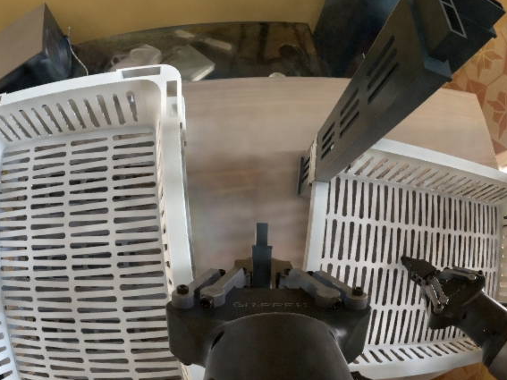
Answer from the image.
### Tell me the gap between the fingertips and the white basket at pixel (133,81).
Roughly 206 mm.

